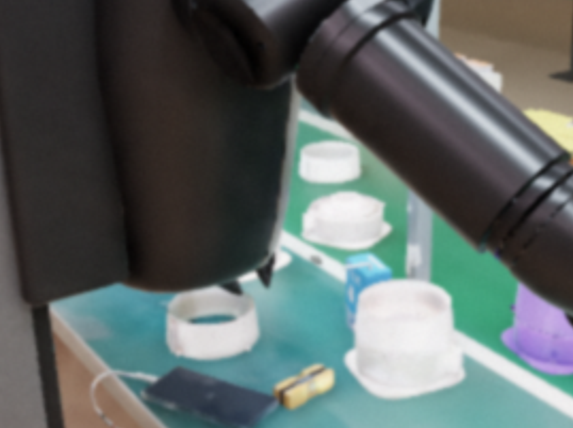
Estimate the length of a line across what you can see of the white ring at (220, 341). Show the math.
True size ~ 11.9 cm
Edge pixels: (166, 330), (255, 315)
Size in pixels = sqrt((255 - 166)**2 + (330 - 315)**2) = 90 px
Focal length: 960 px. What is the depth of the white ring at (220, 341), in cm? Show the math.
Distance from the camera = focal length * true size / size in pixels = 960 * 11.9 / 90 = 126.9 cm
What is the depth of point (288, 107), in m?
0.801
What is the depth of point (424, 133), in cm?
58.4
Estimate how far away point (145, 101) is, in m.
0.737
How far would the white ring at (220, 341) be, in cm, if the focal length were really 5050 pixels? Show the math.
Distance from the camera = focal length * true size / size in pixels = 5050 * 11.9 / 90 = 667.7 cm
